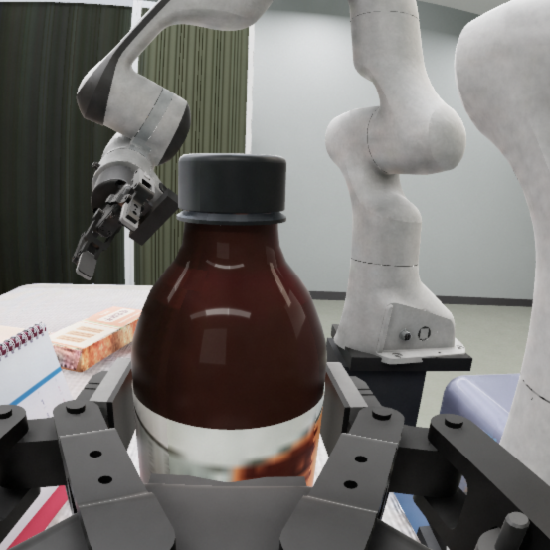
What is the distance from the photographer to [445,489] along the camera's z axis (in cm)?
10.2

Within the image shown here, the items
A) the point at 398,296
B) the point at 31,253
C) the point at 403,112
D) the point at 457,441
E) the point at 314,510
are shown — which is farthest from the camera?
the point at 31,253

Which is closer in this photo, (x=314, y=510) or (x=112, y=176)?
(x=314, y=510)

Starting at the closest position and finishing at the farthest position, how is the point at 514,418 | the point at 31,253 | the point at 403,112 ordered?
the point at 514,418 → the point at 403,112 → the point at 31,253

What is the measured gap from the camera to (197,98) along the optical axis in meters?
1.721

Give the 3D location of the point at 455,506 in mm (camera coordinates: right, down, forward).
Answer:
(47, 58, 99)

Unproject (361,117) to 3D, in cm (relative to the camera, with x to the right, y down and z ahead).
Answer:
(13.6, -24.3, 67.1)

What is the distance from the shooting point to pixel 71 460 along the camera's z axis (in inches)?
2.85

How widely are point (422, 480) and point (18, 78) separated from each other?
1.754 metres

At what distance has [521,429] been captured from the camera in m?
0.233

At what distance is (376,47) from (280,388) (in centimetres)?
63.3

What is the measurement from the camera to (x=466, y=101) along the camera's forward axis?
269 mm

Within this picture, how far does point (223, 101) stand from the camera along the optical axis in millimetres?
1780

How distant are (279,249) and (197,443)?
5.7 centimetres

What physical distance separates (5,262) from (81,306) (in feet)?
2.601

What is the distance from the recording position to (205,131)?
1765mm

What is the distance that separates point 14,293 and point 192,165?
1077mm

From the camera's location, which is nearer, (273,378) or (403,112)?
(273,378)

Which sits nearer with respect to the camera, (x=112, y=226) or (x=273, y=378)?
(x=273, y=378)

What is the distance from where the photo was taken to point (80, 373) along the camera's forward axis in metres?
0.577

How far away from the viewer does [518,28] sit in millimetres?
212

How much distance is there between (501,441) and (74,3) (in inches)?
72.33

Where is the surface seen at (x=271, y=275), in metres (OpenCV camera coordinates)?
(-0.001, 0.000, 0.119)
